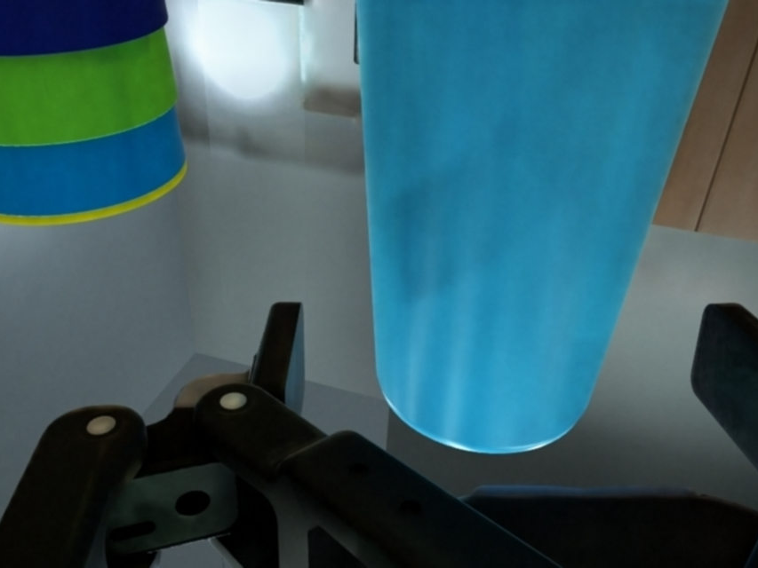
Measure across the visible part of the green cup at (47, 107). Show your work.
Physical span ≈ 2.8 cm
Edge pixels: (43, 55), (51, 144)
Apparent span = √((51 - 43)² + (144 - 55)²) = 89 px
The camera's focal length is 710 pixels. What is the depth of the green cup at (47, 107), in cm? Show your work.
Depth = focal length · physical span / apparent span = 710 · 2.8 / 89 = 22.3 cm
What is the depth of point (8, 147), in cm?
23.7
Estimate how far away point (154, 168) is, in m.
0.27
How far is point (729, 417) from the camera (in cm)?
14.3
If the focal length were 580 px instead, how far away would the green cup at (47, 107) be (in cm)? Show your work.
Depth = focal length · physical span / apparent span = 580 · 2.8 / 89 = 18.2 cm
